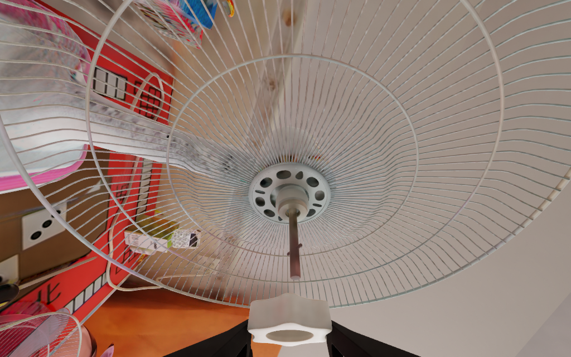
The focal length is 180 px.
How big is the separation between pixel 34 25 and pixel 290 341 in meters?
0.409

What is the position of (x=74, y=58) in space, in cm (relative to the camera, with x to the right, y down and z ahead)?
(-28.2, -16.1, 24.3)

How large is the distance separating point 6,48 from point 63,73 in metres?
0.046

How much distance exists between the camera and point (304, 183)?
0.197m

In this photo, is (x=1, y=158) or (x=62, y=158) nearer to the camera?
(x=1, y=158)

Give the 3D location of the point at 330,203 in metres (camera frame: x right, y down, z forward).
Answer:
(0.056, 0.032, 0.227)

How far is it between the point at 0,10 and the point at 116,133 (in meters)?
0.135

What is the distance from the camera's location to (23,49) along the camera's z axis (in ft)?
0.637

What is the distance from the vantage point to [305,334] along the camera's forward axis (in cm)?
12.6

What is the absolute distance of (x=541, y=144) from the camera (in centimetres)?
13.4

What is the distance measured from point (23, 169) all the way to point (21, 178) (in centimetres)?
17.2

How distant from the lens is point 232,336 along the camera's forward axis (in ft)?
0.285

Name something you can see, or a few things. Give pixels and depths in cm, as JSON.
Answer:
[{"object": "white plastic locking nut", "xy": [276, 317], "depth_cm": 10.5}, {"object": "power cord", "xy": [116, 287], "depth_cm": 52.7}]

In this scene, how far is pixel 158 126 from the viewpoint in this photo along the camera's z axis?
0.237 m

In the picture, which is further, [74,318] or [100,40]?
[74,318]

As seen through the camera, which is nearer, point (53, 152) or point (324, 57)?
point (324, 57)

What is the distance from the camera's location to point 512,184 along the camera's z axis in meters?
0.161

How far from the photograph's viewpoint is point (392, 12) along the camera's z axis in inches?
4.32
